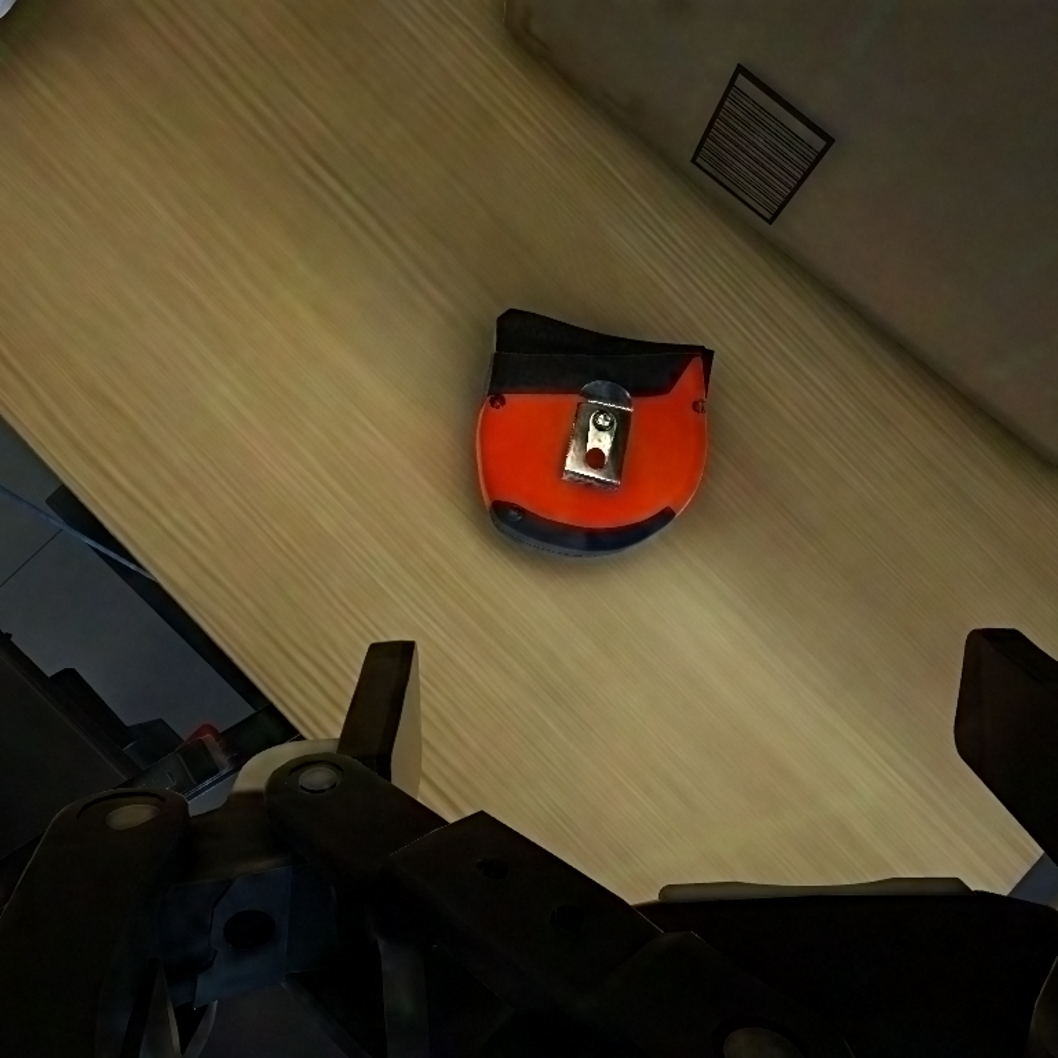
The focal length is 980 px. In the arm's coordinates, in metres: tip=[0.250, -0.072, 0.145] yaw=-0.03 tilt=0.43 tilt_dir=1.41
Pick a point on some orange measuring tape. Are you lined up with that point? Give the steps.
Orange measuring tape: at (623, 458)
Going straight down, the gripper lands at: (549, 652)
Offset right in the picture ≈ 0.022 m
Offset up in the picture ≈ 0.064 m
Picture right, in the arm's axes = (cos(yaw), sin(yaw)) = (cos(-0.03), sin(-0.03)) = (1.000, -0.030)
Picture up, in the arm's axes = (-sin(yaw), cos(yaw)) = (0.030, 1.000)
Move = offset right × picture right + offset up × picture up = 0.022 × (1.000, -0.030) + 0.064 × (0.030, 1.000) = (0.024, 0.063) m
New position = tip + move = (0.250, -0.072) + (0.024, 0.063) = (0.274, -0.009) m
Length of the move = √(0.024² + 0.063²) = 0.067 m
Lined up (within 0.02 m)? 0.067 ≥ 0.02, so no
